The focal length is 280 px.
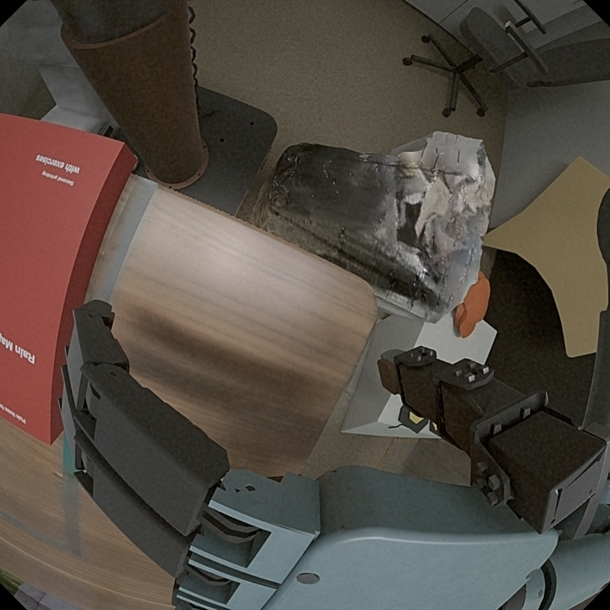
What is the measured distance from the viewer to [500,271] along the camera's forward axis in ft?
4.402

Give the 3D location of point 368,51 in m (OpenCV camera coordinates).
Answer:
(0.334, -1.334, 1.050)

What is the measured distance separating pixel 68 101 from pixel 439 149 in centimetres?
117.8

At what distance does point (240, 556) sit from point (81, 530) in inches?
13.78

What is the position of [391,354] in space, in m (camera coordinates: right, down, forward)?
(0.051, 0.029, 0.160)

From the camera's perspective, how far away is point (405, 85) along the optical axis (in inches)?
44.52

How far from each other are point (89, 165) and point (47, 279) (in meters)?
0.080

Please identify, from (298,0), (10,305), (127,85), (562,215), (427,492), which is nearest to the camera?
(427,492)

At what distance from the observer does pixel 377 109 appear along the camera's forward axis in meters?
1.109

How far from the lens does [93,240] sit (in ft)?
0.517

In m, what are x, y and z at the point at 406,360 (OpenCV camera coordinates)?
(0.049, 0.027, 0.130)

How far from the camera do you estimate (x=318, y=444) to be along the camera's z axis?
124.8 centimetres

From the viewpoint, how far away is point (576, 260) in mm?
749

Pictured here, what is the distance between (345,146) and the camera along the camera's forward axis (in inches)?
43.04

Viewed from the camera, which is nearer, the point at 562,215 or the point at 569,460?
the point at 569,460

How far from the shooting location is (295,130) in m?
1.025

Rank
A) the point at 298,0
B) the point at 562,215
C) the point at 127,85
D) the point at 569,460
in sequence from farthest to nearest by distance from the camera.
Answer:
1. the point at 298,0
2. the point at 562,215
3. the point at 127,85
4. the point at 569,460

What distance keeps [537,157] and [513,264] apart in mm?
678

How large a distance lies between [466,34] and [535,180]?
85.6cm

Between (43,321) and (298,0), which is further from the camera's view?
(298,0)

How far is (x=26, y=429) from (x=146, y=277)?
0.172 meters

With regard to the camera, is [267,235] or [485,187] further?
[485,187]

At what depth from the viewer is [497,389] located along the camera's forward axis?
8.0cm
